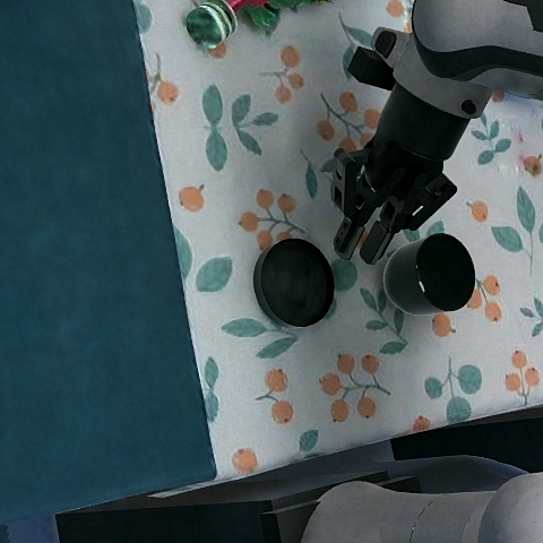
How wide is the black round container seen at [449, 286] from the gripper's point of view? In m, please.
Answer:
0.09 meters
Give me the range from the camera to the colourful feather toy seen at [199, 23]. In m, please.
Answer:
1.41 meters
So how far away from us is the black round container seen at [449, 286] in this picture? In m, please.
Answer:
1.52 meters
